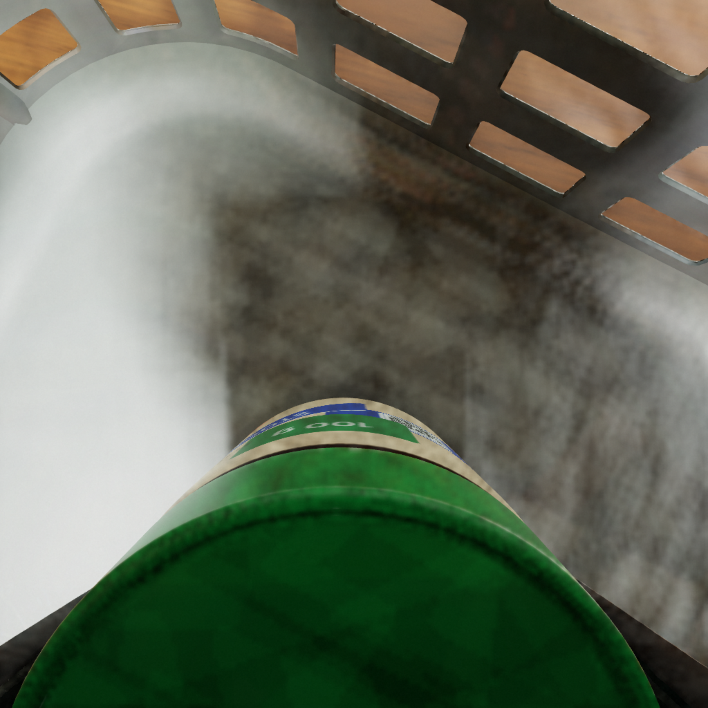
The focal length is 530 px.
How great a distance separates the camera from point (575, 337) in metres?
0.14

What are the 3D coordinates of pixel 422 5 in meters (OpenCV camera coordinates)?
(0.022, -0.114, 0.173)

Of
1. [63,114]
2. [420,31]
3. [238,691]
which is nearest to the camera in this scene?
[238,691]

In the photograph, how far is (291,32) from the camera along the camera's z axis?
172 millimetres

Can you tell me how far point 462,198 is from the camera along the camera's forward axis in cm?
14.1

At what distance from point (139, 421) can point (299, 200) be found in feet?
0.24

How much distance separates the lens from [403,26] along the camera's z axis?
173mm

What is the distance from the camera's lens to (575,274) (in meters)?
0.14

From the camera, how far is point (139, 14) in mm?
172

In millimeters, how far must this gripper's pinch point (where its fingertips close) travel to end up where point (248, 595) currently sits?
46

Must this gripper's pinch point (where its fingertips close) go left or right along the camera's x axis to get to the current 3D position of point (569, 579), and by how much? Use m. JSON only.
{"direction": "right", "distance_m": 0.022}

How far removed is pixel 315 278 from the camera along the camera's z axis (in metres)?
0.14

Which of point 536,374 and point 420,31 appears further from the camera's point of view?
point 420,31

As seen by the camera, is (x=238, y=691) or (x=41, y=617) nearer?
(x=238, y=691)

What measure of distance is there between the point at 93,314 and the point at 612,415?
0.14 m

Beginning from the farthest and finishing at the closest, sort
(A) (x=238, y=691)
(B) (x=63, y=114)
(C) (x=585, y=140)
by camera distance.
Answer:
(B) (x=63, y=114) > (C) (x=585, y=140) > (A) (x=238, y=691)

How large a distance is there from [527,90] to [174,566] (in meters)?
0.18

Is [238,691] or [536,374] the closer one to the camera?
[238,691]

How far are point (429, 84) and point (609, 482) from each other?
11.2 cm

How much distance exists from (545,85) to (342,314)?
0.344ft

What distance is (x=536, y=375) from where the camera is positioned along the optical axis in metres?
0.14

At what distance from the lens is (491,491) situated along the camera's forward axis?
0.07 meters

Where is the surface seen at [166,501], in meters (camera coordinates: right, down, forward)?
(-0.051, 0.040, 0.145)

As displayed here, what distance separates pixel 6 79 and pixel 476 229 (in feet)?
0.39

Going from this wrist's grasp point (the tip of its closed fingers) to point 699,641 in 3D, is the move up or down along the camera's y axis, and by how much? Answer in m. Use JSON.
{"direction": "down", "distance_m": 0.035}

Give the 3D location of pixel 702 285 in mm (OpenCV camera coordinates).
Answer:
(86, -17, 131)

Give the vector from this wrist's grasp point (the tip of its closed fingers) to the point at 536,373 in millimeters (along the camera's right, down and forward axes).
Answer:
(52, -38, 57)
